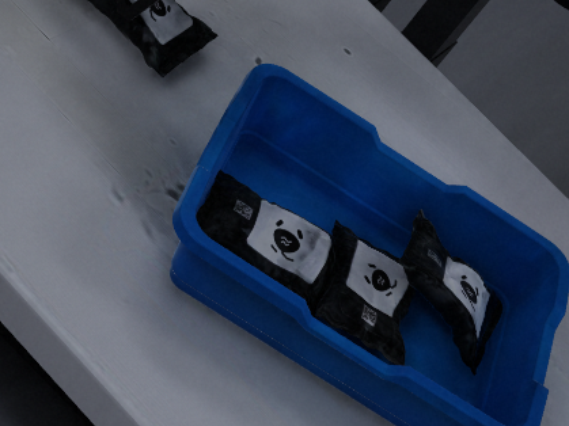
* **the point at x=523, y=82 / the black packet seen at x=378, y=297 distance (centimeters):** 184
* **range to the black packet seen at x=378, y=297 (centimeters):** 128
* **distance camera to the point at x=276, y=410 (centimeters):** 119
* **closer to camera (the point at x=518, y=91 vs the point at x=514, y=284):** point at x=514, y=284
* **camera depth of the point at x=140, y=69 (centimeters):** 135
